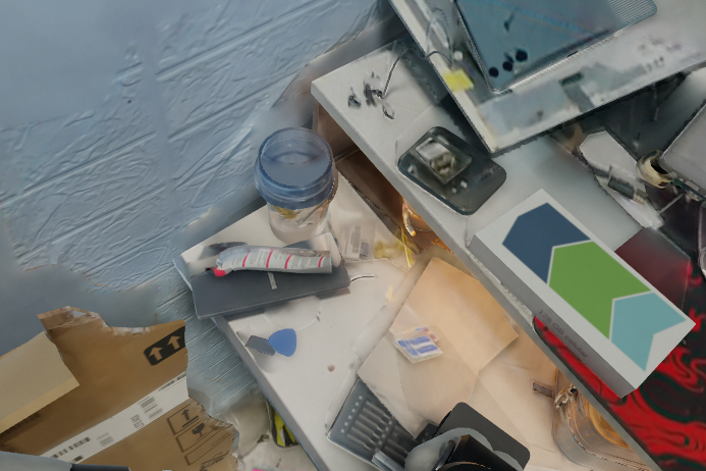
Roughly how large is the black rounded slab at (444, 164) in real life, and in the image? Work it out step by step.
Real size ≈ 8.6 cm
Opposite edges: (414, 143), (490, 197)
Apparent size = √((490 − 414)² + (197 − 143)²) = 93 px
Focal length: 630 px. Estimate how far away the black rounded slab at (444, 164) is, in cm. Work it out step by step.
Distance = focal length × real size ÷ apparent size = 630 × 8.6 ÷ 93 = 58.3 cm
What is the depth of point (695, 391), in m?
0.498
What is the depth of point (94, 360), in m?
0.626
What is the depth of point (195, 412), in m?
0.889
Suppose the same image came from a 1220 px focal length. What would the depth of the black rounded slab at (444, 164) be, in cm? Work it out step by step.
Distance = focal length × real size ÷ apparent size = 1220 × 8.6 ÷ 93 = 112.8 cm
